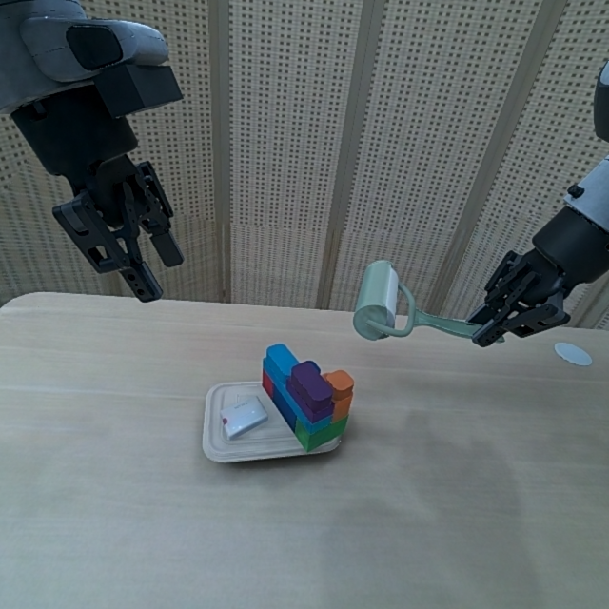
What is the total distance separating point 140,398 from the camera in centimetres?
55.5

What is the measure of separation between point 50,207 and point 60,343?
1.760 ft

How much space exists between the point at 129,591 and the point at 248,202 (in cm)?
129.5

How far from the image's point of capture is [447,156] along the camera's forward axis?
123.5 cm

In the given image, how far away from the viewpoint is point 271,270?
162.3 centimetres

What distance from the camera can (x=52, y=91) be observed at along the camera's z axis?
0.237 meters

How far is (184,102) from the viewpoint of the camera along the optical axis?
3.832ft

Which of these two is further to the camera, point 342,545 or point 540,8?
point 540,8

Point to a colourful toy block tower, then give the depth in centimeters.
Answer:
[310, 418], 41.1 centimeters

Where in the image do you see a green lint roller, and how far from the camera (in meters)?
[381, 318], 0.407 meters

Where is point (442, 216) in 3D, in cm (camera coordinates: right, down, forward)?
(53.2, -33.8, 134.6)

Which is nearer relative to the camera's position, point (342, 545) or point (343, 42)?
point (342, 545)

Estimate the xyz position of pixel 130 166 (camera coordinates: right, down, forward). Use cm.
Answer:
(-16.1, -12.7, 32.5)

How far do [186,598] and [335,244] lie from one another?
52.42 inches

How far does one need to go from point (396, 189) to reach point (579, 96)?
57.0cm

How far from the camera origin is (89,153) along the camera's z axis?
10.31 inches

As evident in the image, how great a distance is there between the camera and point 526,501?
1.569 ft

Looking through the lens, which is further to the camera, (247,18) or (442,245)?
(442,245)

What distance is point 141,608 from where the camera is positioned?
0.351 metres
